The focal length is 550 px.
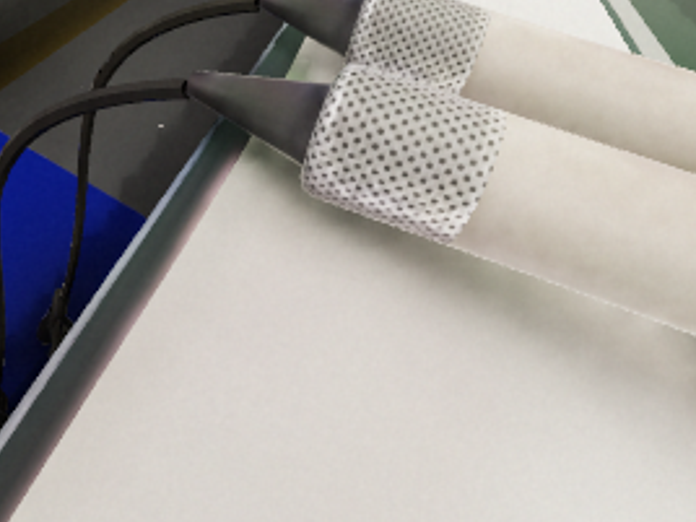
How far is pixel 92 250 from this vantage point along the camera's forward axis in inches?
20.32

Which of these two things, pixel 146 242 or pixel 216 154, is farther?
pixel 216 154

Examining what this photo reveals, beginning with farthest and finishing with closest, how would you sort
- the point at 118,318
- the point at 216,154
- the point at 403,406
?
the point at 216,154, the point at 403,406, the point at 118,318

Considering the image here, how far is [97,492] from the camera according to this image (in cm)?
8.7

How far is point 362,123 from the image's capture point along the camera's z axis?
0.458 ft

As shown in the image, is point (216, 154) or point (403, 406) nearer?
point (403, 406)

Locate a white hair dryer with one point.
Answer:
[557, 229]

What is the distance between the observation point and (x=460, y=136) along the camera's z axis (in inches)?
5.57

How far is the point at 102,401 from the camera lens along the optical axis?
0.316 ft

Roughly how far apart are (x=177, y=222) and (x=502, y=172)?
0.263 feet

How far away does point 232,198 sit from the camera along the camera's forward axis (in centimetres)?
14.8

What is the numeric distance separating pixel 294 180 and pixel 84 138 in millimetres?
165

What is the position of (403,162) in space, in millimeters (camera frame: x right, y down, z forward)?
(12, -25, 141)

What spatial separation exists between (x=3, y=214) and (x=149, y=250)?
0.463m

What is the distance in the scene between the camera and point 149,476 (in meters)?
0.094

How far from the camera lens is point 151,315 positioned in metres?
0.113

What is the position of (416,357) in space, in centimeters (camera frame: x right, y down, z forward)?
(1.6, 2.4, 14.9)

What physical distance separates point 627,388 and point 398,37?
0.137 m
